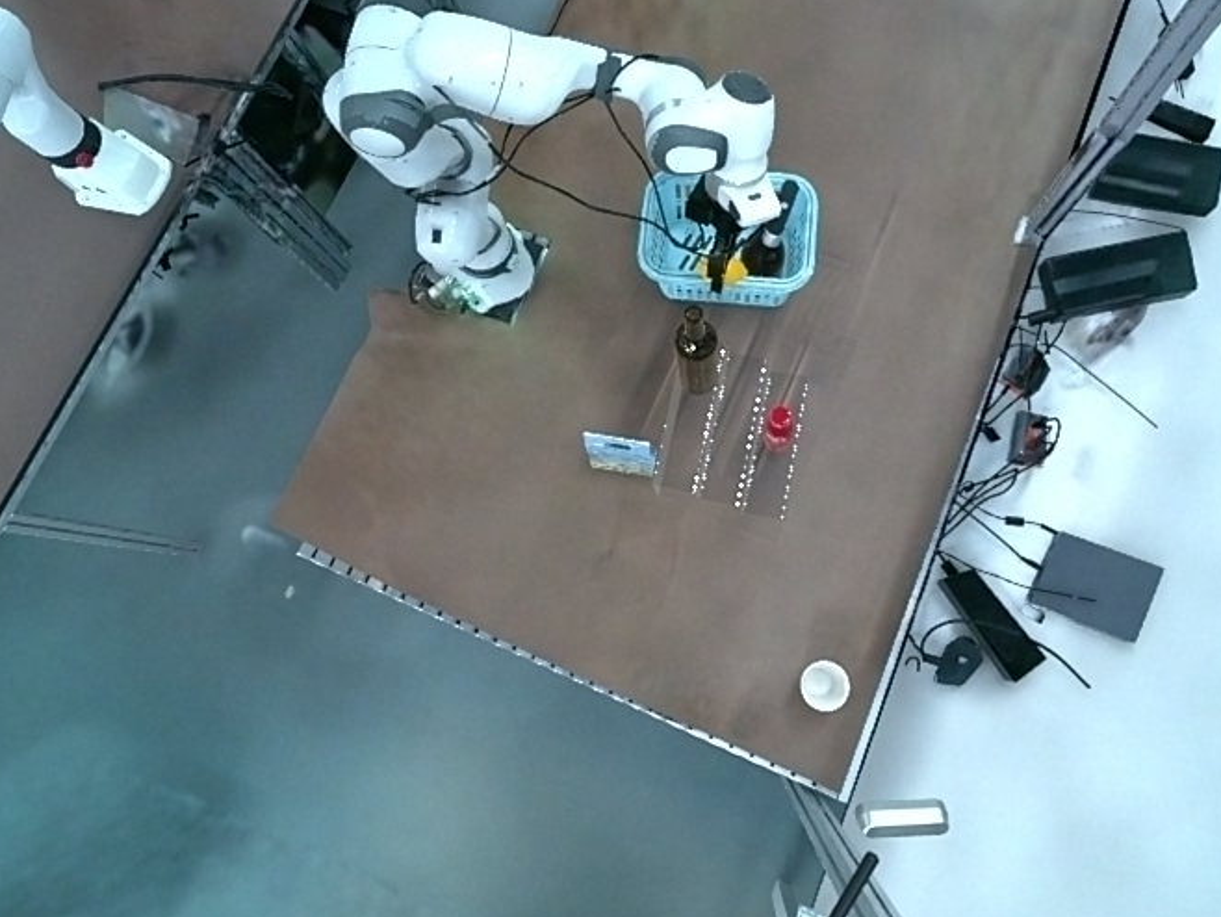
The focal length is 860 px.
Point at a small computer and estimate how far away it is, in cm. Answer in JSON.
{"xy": [1105, 581], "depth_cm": 155.6}
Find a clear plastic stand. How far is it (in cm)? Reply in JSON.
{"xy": [698, 439], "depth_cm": 153.7}
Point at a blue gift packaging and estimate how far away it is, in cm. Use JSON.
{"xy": [607, 459], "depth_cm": 163.6}
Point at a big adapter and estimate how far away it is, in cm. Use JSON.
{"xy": [1019, 659], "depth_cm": 151.5}
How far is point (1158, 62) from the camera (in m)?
1.213
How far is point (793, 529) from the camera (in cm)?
164.2
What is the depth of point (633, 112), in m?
1.865
